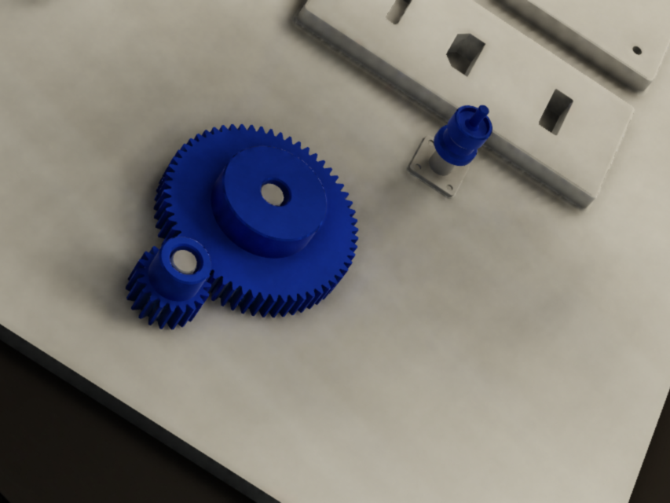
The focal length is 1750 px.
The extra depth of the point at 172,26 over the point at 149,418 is 7.7 centimetres.
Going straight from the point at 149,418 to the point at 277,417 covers 3.9 centimetres.
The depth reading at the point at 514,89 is 59.8 centimetres.
